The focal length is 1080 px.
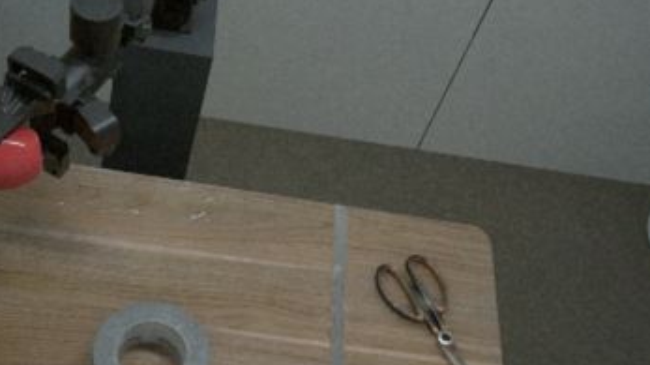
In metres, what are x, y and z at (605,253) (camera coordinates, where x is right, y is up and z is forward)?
(0.702, -0.178, 2.707)

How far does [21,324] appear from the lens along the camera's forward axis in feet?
4.14

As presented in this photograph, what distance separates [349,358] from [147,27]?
18.66 inches

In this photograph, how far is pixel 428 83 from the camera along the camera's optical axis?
2.56 m

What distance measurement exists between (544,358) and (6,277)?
4.923 ft

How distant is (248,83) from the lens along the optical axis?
2561mm

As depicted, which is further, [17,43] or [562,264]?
[562,264]

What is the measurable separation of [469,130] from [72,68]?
1.62 m

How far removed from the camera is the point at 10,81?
3.762ft

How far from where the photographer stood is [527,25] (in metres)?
2.41

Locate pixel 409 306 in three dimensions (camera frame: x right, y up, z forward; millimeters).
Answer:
(110, -161, 1411)

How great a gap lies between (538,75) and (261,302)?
1.38m

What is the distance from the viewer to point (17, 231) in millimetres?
1336

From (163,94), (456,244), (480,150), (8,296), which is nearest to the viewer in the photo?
(8,296)

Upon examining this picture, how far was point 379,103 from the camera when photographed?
2.62 meters

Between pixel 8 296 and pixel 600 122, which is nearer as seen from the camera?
pixel 8 296

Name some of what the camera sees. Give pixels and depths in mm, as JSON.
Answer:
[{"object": "red apple", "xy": [19, 148], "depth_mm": 1138}]

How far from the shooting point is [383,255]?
1449 millimetres
